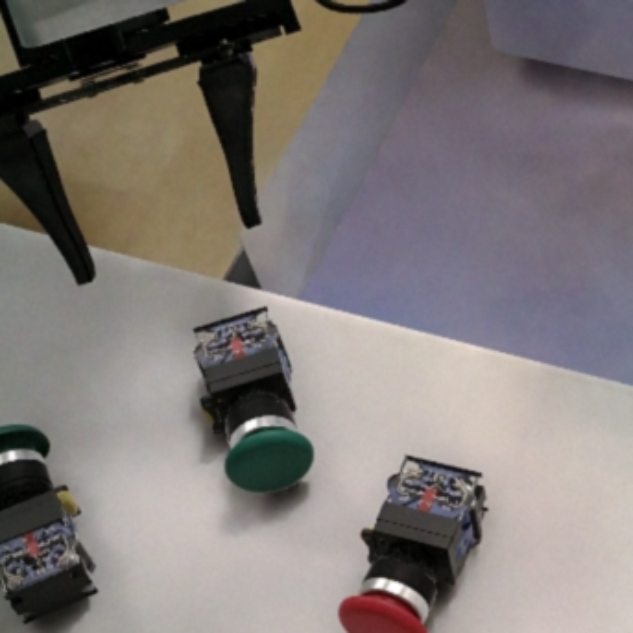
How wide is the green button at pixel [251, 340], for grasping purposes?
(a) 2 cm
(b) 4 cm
(b)
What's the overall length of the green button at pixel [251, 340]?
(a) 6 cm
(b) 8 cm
(b)
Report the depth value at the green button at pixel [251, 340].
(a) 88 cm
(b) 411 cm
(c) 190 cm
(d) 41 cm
(a)
